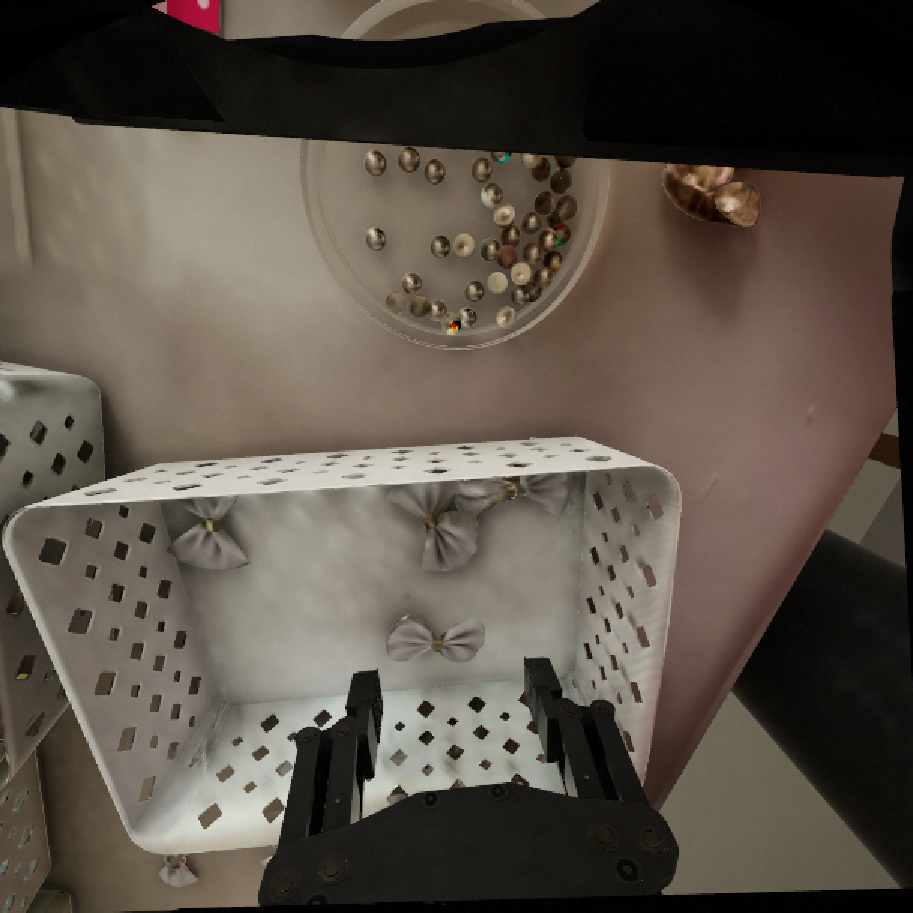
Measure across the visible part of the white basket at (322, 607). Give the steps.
Physical size ≈ 19.1 cm
Edges: (55, 669), (669, 613)
Size in pixels = √((669 - 55)² + (669 - 613)²) = 617 px
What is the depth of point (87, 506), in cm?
15.1
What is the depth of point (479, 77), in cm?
1.4
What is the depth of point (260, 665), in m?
0.217
